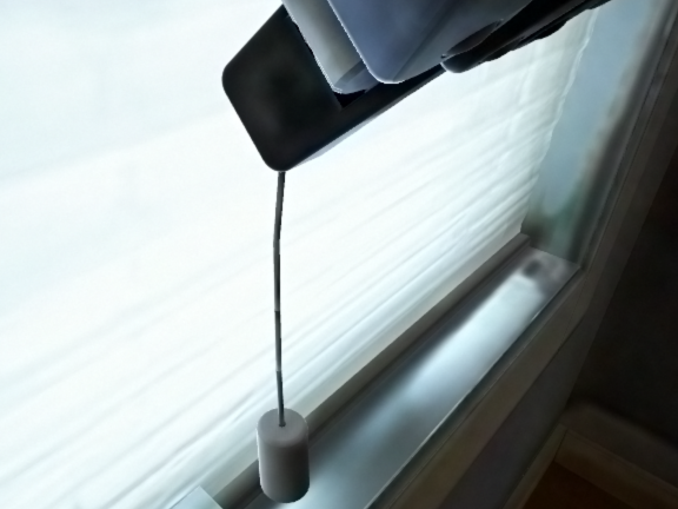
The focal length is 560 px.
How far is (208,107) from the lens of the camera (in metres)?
0.130

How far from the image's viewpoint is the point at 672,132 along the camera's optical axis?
0.635 metres

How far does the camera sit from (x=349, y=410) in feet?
0.942

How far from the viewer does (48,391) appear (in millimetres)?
130

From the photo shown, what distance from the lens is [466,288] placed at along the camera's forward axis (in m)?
0.378

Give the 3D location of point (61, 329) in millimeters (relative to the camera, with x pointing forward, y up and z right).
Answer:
(123, -18, -67)

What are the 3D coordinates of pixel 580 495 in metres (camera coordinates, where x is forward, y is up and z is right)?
(0.918, -0.337, 0.321)

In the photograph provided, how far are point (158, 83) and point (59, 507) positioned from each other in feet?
0.409

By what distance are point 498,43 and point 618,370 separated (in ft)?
2.879

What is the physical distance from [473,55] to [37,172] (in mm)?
81

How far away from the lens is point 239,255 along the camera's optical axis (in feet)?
0.557

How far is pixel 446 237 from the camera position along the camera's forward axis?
0.326m

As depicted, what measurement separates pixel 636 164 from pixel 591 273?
0.084 metres

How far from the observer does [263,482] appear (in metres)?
0.145

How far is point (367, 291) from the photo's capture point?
27.0cm

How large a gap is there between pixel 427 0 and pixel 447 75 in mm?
211

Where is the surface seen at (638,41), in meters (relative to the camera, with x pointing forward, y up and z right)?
(0.363, 0.125, 0.165)
